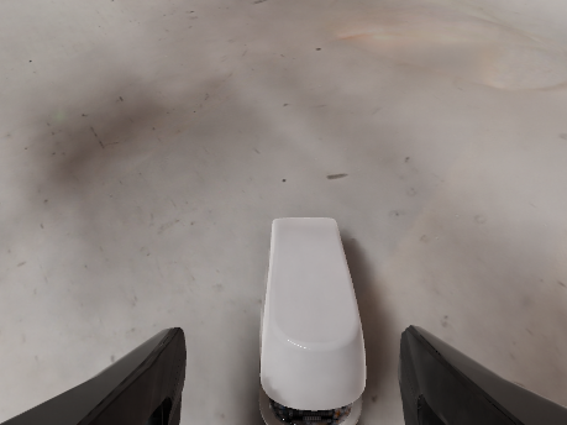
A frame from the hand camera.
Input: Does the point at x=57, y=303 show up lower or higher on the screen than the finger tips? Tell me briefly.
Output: The point at x=57, y=303 is higher in the camera image.
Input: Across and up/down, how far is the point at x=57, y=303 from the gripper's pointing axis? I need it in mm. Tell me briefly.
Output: Move the gripper 75 millimeters left and 16 millimeters down.
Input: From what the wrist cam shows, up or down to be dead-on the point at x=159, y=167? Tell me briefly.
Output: Move up in the image.
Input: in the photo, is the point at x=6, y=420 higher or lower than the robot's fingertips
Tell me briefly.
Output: In the photo, the point at x=6, y=420 appears lower than the robot's fingertips.
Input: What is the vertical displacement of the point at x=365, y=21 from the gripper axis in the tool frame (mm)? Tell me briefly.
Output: I'd say 73 millimeters up.
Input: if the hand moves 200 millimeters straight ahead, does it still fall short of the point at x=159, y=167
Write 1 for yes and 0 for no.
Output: 0
